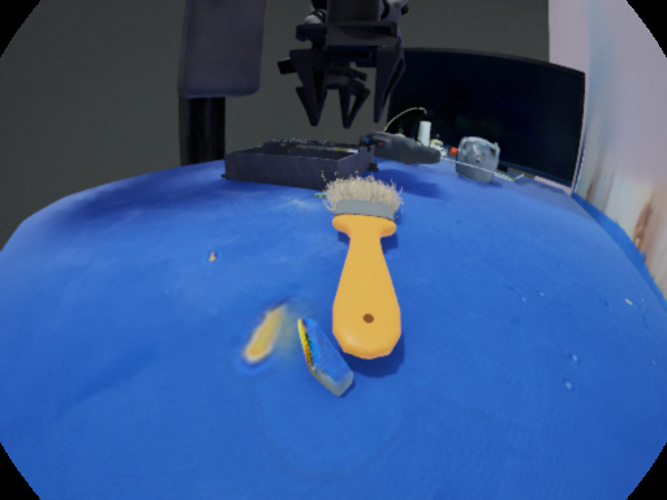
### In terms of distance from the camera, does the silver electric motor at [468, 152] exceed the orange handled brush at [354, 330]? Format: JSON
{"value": true}

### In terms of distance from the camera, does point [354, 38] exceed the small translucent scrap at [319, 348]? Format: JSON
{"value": true}

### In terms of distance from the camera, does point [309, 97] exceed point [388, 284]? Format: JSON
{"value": true}

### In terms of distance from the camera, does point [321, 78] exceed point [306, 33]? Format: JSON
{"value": true}

